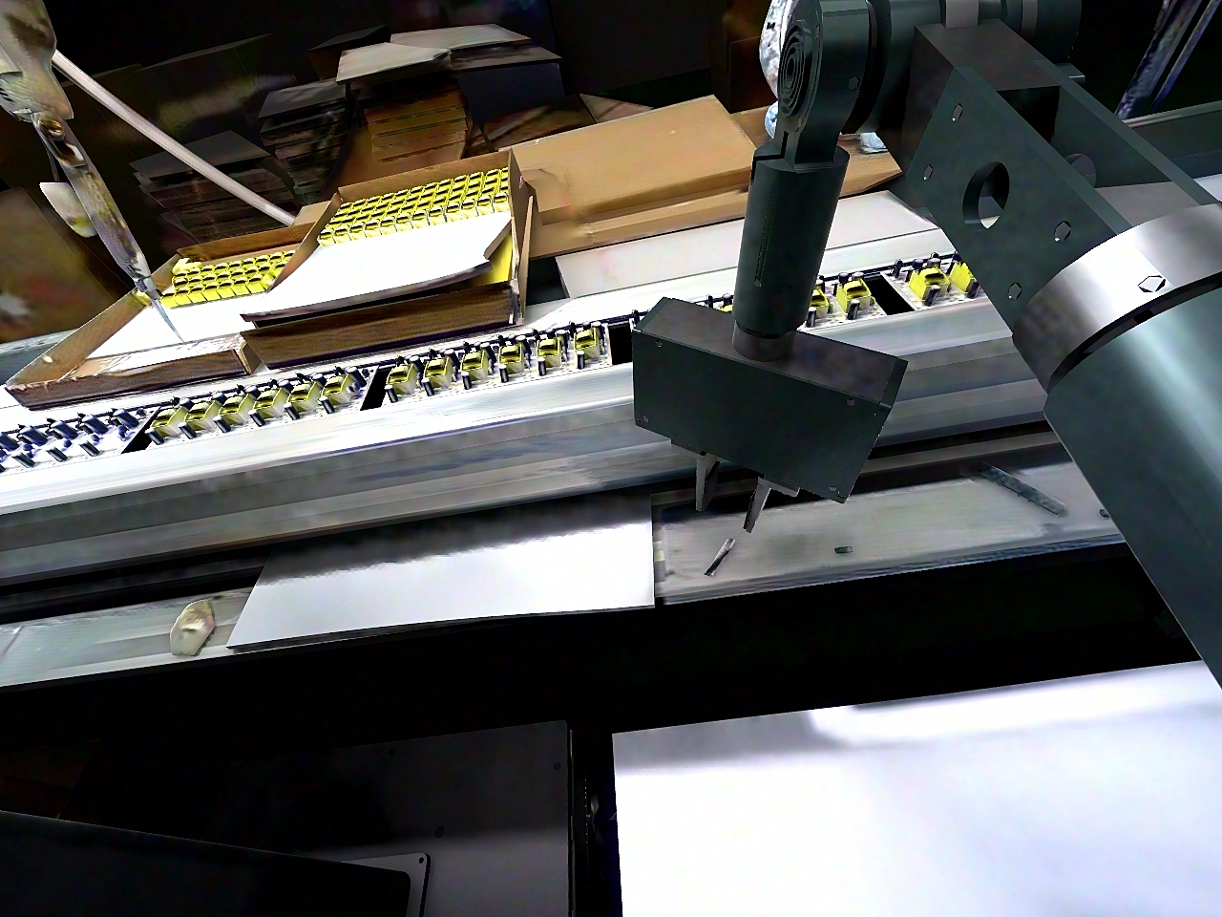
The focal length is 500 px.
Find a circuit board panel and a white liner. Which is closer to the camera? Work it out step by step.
Circuit board panel: pixel (179, 421), depth ≈ 48.7 cm
White liner: pixel (334, 279), depth ≈ 54.7 cm
Depths: 48.7 < 54.7
Closer to the camera: circuit board panel
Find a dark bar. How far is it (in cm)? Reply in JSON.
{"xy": [1032, 497], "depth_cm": 43.9}
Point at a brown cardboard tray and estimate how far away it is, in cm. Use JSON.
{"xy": [141, 372], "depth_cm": 52.7}
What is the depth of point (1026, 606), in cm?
99.8
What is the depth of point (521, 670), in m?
1.084
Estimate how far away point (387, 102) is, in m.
1.674
